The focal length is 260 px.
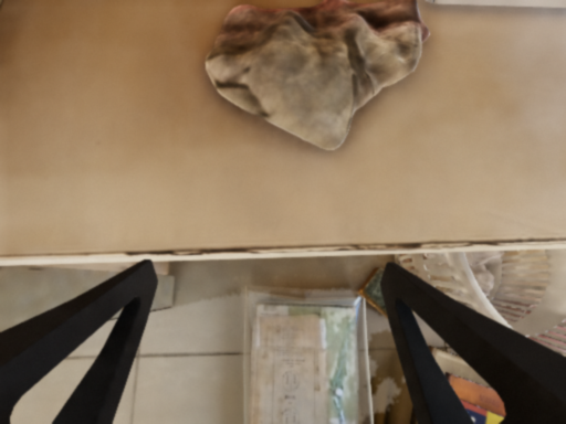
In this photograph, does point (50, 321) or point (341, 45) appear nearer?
point (50, 321)

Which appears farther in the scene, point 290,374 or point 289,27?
point 290,374

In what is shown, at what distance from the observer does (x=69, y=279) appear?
29.5cm

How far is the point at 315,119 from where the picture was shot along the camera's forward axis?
0.577 feet

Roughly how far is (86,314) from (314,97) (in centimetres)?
16.4

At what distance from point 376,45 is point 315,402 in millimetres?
528

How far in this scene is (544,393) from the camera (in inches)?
1.95

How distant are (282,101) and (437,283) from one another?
0.343 m

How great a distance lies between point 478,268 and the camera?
1.645 ft

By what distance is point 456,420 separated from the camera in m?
0.083

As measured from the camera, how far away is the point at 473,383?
17.14 inches

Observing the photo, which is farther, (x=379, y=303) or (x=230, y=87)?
(x=379, y=303)

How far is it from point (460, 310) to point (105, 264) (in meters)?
0.430

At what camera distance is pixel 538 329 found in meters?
0.377

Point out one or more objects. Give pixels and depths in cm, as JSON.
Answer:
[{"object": "crumpled rag", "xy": [339, 71], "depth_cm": 18.1}]

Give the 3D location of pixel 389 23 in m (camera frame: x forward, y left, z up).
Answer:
(0.211, -0.086, 0.152)

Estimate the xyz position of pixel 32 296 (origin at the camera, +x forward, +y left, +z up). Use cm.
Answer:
(25.2, 24.2, -8.2)

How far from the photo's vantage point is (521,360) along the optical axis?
0.056 m
